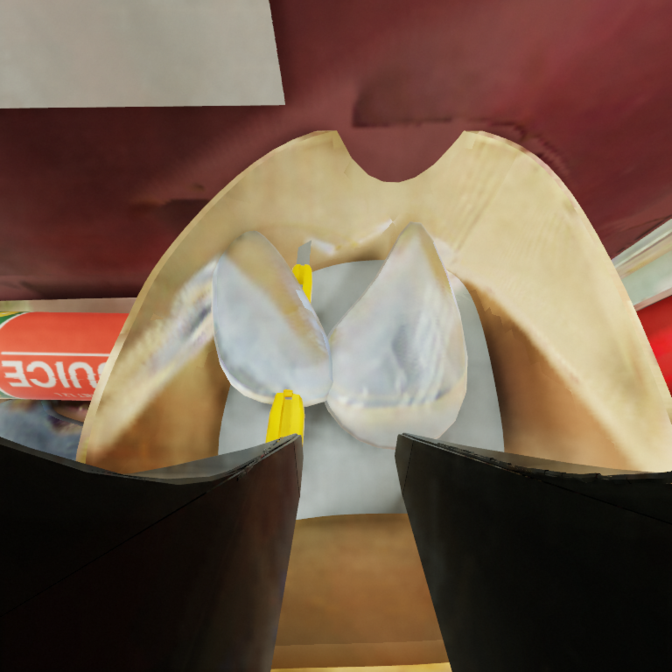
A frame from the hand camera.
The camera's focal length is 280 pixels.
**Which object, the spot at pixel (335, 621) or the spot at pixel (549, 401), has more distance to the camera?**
The spot at pixel (549, 401)

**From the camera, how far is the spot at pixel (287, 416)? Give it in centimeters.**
15.9 centimeters

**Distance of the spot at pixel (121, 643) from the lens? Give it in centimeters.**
1.9 centimeters

